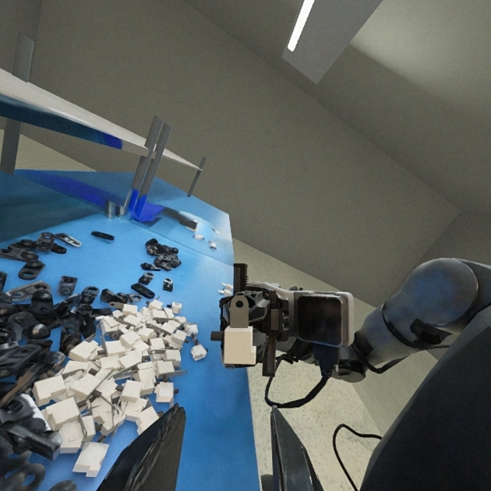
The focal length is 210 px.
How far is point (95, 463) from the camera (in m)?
0.172
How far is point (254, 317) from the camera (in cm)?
13.0
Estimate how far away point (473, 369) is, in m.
0.145
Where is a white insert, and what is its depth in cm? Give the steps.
Pixel: (234, 343)
Opposite edges: (210, 335), (252, 329)
Size in pixels = √((252 − 210)² + (335 − 329)²) = 42 px
True size ≈ 2.2 cm
Depth = focal length × true size / size in pixels = 210 × 2.2 / 42 = 11.0 cm
